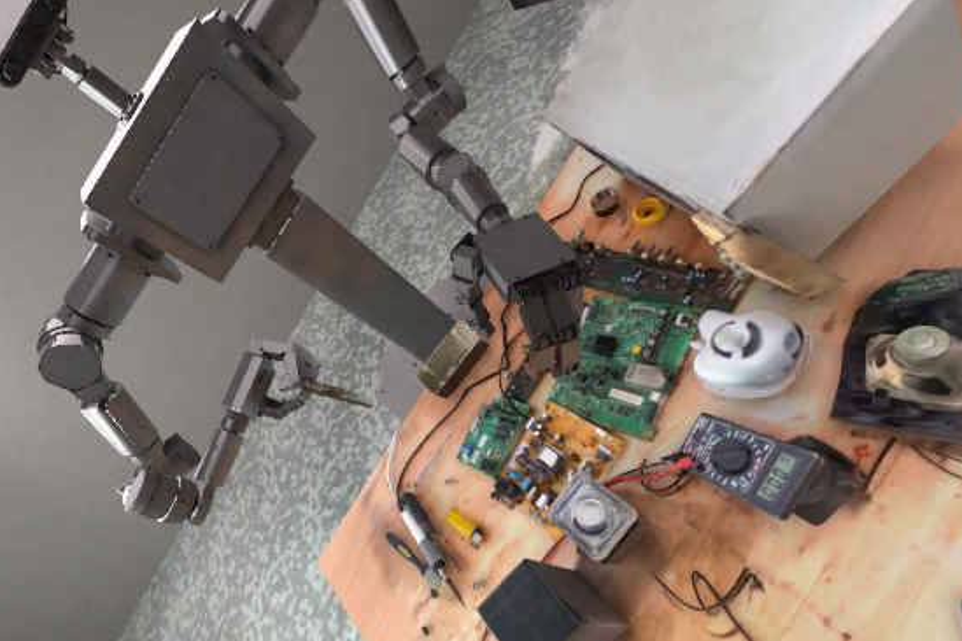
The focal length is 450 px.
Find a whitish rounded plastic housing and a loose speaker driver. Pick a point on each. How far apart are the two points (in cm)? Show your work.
Whitish rounded plastic housing: at (773, 352), depth: about 47.7 cm
Loose speaker driver: at (917, 377), depth: about 42.1 cm
Difference in the image plane: about 9.3 cm
Depth difference = 47.7 - 42.1 = 5.6 cm
Total distance = sqrt(difference in the image plane^2 + depth difference^2) = sqrt(9.3^2 + 5.6^2) = 10.9 cm
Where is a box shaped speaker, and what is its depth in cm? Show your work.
Location: (589, 517)
Edge pixels: (578, 545), (616, 495)
Span in the image = sqrt((616 - 578)^2 + (545 - 495)^2) = 63 px
Real span: about 7.3 cm
Depth = focal length * real span / span in the image = 450 * 7.3 / 63 = 52.1 cm
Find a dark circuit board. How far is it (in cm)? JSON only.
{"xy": [612, 272], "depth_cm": 70.9}
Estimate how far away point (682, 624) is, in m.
0.497
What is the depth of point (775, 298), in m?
0.559
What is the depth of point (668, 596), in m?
0.514
